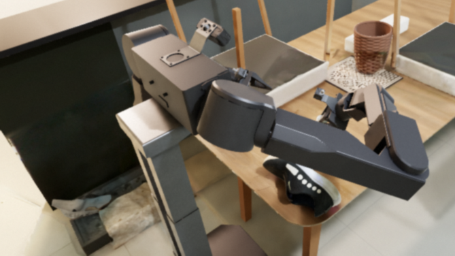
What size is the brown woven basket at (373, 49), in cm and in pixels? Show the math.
Real size: about 23.4 cm
Edges: (373, 20), (373, 74)
Apparent size = 74 - 20 = 54 px
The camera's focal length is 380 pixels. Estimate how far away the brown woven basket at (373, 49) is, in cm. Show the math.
Distance from the camera = focal length * real size / apparent size = 380 * 23.4 / 54 = 164.7 cm
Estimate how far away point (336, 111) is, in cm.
109.5
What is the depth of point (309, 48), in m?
1.915
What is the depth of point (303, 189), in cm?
110.0
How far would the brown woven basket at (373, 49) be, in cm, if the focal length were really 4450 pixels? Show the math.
Distance from the camera = focal length * real size / apparent size = 4450 * 23.4 / 54 = 1928.3 cm
